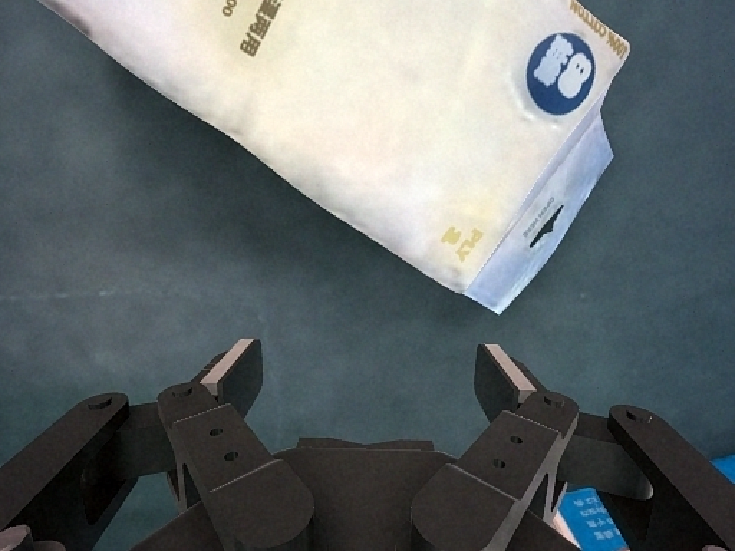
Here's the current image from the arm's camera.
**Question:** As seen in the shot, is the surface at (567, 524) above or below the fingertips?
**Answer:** below

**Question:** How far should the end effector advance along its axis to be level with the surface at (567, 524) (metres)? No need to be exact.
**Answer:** 0.06 metres

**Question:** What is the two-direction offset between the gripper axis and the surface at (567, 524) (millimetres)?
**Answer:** right by 128 millimetres / down by 142 millimetres

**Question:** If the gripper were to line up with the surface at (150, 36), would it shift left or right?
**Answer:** left

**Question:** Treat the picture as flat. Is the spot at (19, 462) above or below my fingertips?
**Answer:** below

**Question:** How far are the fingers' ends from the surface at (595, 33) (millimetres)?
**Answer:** 147 millimetres

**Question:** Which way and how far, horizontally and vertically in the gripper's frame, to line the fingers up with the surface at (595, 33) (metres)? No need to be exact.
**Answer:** right by 0.08 metres / up by 0.12 metres

